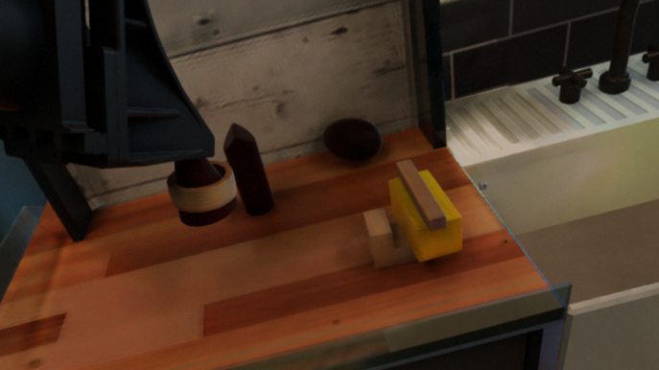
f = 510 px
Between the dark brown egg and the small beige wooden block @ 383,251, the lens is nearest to the small beige wooden block.
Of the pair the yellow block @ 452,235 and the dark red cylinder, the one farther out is the dark red cylinder.
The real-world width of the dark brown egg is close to 3.8 cm.
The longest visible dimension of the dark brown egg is 5.5 cm.
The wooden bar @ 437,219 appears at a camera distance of 29.9 cm.
